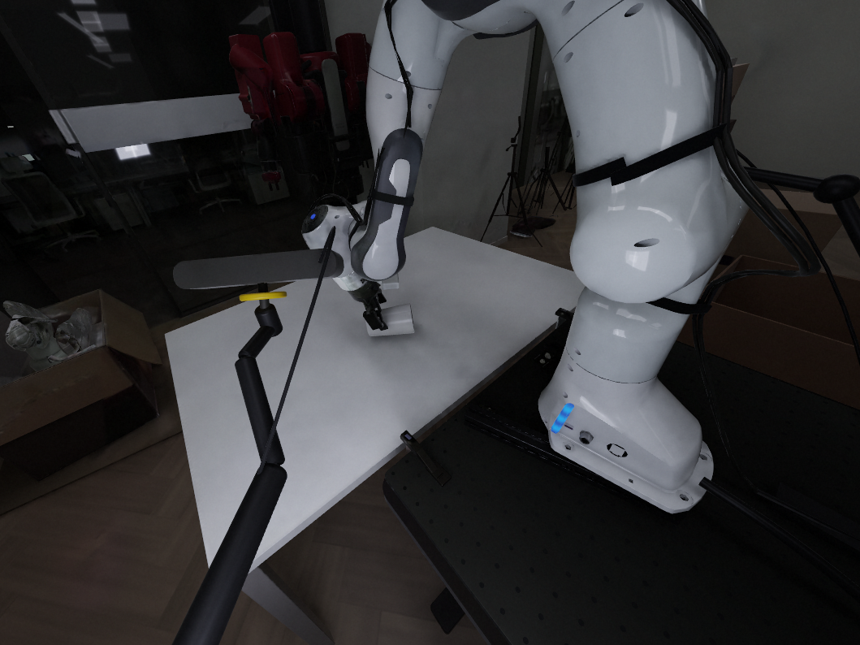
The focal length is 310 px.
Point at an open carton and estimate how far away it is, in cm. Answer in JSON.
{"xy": [37, 400], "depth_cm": 127.7}
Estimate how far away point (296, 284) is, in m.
1.186
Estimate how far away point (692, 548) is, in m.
0.388
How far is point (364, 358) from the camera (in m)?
0.810
